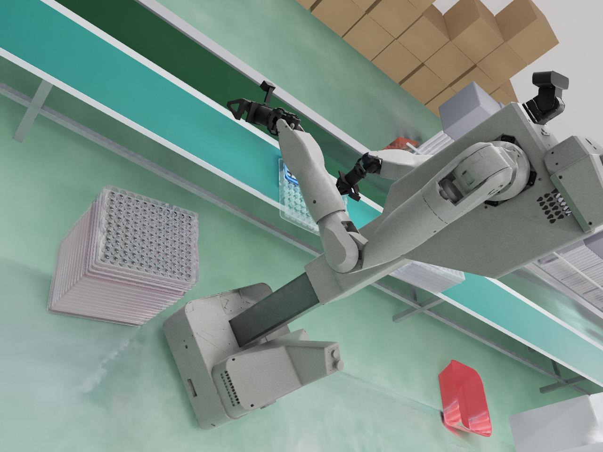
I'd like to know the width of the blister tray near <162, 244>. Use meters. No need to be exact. 0.4
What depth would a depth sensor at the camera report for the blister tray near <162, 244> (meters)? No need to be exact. 1.9
